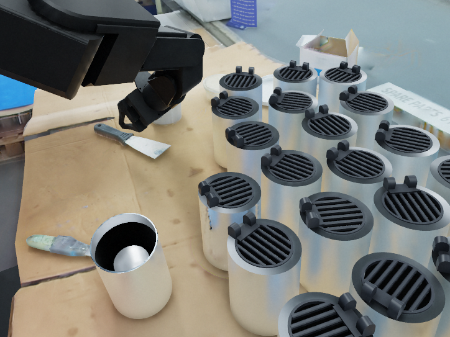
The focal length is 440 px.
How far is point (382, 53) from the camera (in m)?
1.284
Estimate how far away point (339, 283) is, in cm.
52.9
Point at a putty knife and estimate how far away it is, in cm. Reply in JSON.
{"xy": [151, 147], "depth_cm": 86.9}
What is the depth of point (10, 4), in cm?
43.3
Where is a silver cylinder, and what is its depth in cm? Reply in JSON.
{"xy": [261, 252], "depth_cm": 49.4}
